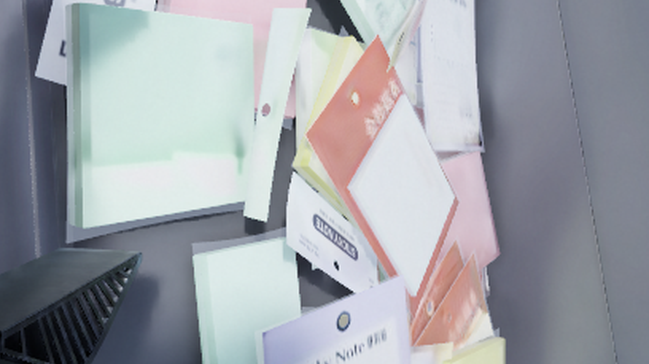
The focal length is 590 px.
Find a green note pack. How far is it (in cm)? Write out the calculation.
Pixel: (199, 139)
Endpoints: (66, 114), (279, 133)
Apparent size = √((279 - 66)² + (133 - 114)²) = 214 px
Actual size ≈ 7.7 cm
Distance = focal length · actual size / apparent size = 590 · 7.7 / 214 = 21.2 cm
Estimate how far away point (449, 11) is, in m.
0.395
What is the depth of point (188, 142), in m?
0.229
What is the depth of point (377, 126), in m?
0.305
